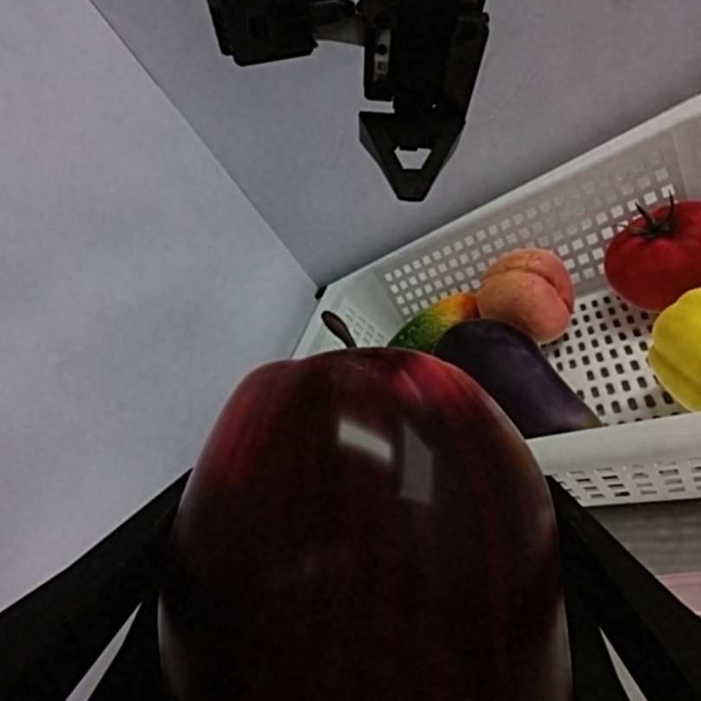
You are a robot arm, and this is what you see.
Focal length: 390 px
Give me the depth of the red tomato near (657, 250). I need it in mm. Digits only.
242
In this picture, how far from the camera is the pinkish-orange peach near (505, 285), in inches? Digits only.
11.5
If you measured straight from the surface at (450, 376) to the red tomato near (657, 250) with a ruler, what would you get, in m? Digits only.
0.266
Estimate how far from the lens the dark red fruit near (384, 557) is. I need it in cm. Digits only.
4.8
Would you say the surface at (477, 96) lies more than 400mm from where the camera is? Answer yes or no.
Yes.
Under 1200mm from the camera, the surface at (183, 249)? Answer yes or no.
Yes.
